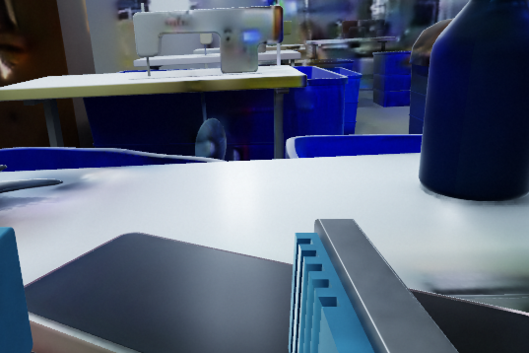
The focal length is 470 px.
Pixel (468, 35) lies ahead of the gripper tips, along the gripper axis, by 21.9 centimetres.
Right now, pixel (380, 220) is 22.1 centimetres from the gripper tips.
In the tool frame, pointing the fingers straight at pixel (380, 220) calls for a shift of 10.0 centimetres right and 6.2 centimetres down.
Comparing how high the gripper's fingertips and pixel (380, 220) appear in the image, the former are lower.
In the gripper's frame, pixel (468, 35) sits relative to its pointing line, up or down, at 3.8 centimetres up.
